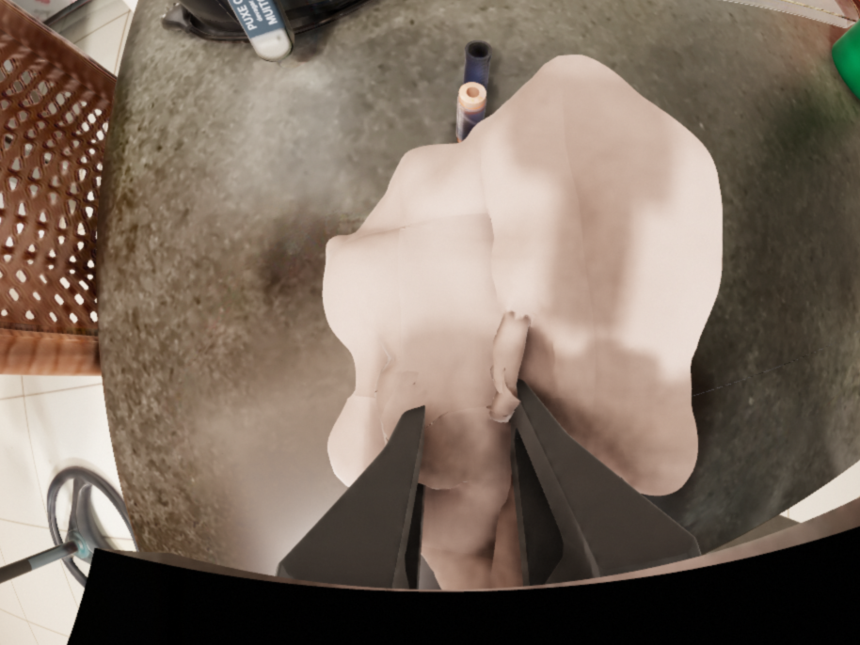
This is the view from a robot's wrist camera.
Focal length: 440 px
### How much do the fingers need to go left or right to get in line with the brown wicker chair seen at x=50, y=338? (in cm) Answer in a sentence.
To be in line with the brown wicker chair seen at x=50, y=338, the fingertips should slide 29.9 cm left.

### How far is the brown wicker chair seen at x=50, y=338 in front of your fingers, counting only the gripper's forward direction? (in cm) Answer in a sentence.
Projected onto the approach axis, the distance from the fingertips to the brown wicker chair seen at x=50, y=338 comes to 8.0 cm.

